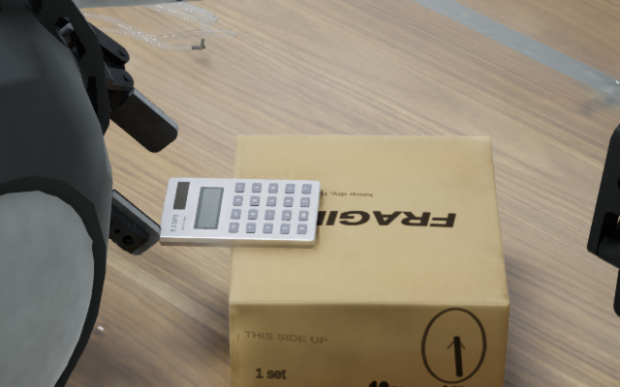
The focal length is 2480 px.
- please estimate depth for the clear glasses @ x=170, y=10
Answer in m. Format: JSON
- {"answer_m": 1.64}
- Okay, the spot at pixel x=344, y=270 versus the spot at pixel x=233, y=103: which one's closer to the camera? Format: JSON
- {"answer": "spot at pixel x=344, y=270"}
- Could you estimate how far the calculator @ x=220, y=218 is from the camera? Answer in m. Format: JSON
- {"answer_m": 1.38}
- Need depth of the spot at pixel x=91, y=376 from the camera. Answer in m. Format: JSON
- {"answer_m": 1.41}
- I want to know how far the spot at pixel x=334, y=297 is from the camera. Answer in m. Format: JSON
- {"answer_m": 1.33}
